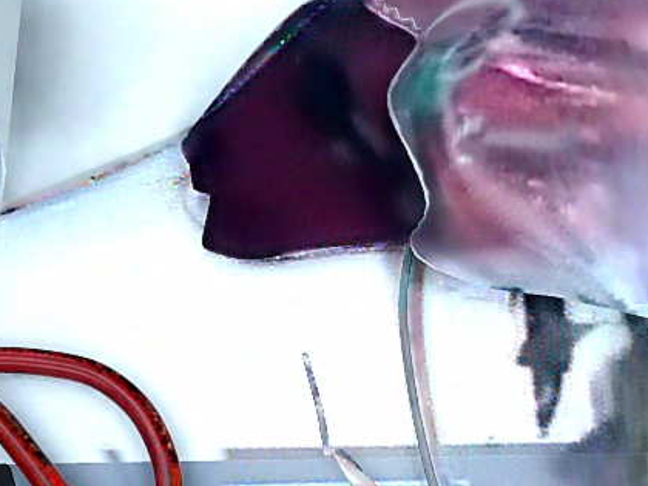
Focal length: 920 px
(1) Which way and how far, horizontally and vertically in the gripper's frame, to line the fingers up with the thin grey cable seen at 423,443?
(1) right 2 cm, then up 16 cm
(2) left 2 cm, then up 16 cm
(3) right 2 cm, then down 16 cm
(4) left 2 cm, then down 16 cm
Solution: 3
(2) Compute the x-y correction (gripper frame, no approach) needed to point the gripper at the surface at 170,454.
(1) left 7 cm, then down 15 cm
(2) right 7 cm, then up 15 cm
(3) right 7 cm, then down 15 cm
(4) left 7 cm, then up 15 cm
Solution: 1
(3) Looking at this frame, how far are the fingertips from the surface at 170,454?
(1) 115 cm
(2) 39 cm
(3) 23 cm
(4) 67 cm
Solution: 3
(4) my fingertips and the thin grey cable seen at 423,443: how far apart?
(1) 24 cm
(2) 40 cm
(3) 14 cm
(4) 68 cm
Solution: 1
